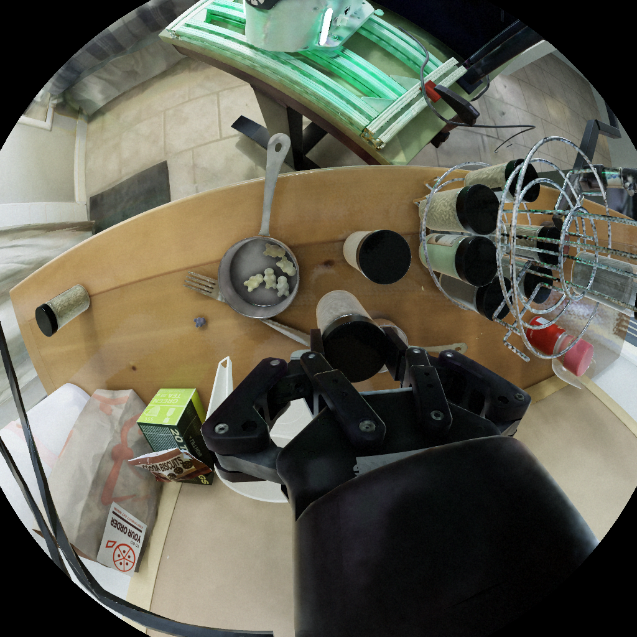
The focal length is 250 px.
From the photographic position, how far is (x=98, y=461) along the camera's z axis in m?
0.189

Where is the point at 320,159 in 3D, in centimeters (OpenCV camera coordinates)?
(1.0, -73.3, 98.3)

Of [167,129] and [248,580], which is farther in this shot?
[167,129]

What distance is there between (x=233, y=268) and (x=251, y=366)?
0.424 feet

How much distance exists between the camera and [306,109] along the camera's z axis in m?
0.333

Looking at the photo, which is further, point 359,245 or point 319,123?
point 319,123

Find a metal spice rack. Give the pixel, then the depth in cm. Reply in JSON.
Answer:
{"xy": [568, 214], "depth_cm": 9.7}

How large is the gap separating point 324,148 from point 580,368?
3.929 ft

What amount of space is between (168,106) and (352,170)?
1386 mm

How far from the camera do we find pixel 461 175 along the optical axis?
0.802ft

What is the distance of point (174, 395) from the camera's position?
1.001 feet

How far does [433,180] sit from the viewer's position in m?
0.215

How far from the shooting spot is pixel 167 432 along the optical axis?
25.3cm

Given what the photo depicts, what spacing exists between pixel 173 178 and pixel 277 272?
45.44 inches

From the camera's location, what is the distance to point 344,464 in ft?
0.211

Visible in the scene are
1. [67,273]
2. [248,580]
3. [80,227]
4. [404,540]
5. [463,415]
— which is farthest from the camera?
[80,227]

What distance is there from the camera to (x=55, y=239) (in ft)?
2.080

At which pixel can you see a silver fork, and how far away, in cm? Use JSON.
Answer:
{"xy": [218, 295], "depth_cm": 27.9}

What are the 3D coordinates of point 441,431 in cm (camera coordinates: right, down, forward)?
(4.1, 3.7, 6.9)
